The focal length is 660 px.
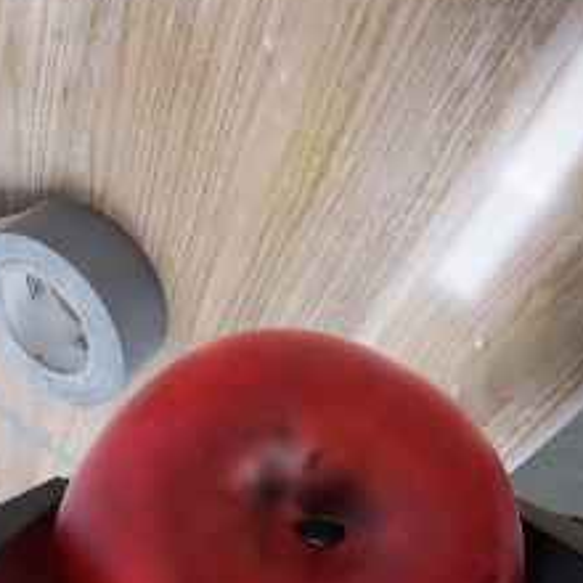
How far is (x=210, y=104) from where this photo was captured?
0.324 metres

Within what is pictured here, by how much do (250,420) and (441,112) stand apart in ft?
0.757

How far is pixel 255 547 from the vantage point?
0.233 feet

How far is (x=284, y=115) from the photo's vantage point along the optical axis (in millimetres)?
310

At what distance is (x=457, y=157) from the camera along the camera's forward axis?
283 millimetres

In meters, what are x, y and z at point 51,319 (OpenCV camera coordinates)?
(-0.171, 0.018, 0.448)

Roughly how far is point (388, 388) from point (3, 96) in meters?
0.380

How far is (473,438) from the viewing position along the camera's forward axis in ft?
0.269

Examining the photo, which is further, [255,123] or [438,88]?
[255,123]

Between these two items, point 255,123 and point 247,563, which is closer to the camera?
point 247,563

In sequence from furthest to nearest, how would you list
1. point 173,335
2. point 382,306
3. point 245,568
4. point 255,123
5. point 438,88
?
point 173,335, point 382,306, point 255,123, point 438,88, point 245,568

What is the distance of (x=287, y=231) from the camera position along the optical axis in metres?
0.344

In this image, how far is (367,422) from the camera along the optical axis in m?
0.079

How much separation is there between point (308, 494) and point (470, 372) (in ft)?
0.903

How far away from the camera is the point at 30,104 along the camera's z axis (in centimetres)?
37.4

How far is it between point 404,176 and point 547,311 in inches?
3.63

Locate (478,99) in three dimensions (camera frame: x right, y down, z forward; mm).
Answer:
(80, -82, 266)

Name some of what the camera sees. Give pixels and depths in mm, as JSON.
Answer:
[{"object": "gray duct tape roll", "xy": [59, 353], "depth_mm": 434}]
